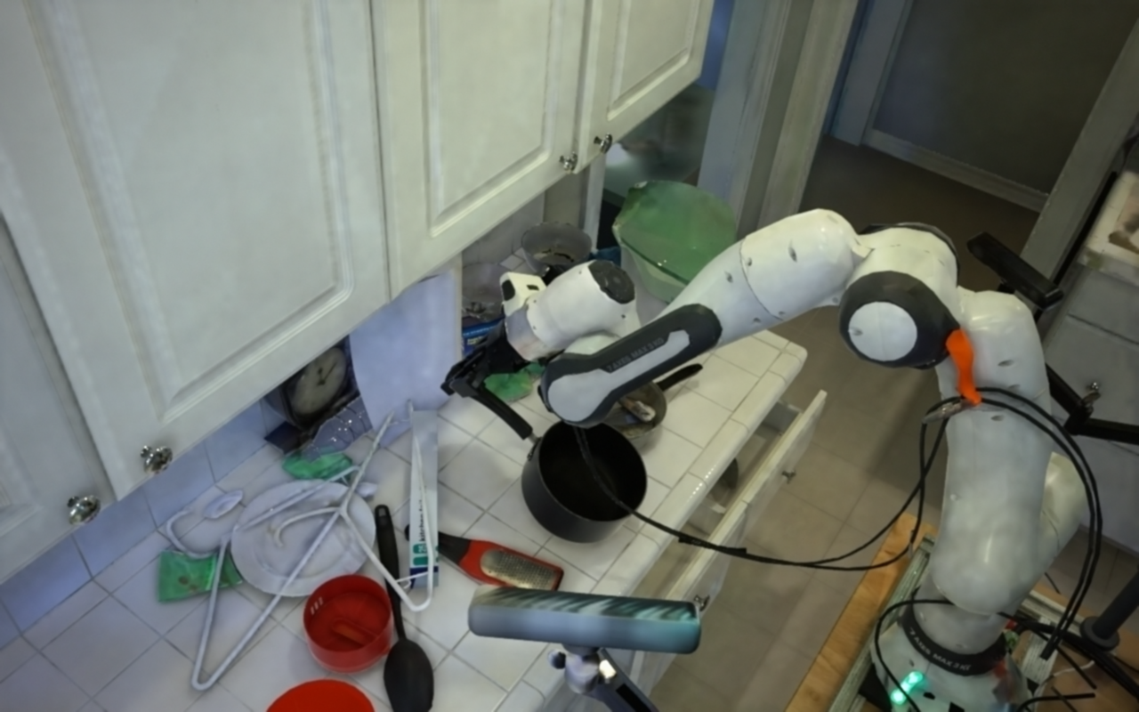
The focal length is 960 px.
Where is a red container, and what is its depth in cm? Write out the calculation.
Position in the image: (349, 610)
Opposite edges: (341, 575), (356, 672)
Size in the image = √((356 - 341)² + (672 - 575)²) = 98 px
Physical size ≈ 13.3 cm
Depth = focal length × physical size / size in the image = 960 × 13.3 / 98 = 130.3 cm
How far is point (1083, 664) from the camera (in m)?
1.448
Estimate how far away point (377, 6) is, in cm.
91.3
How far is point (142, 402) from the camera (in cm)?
88.3
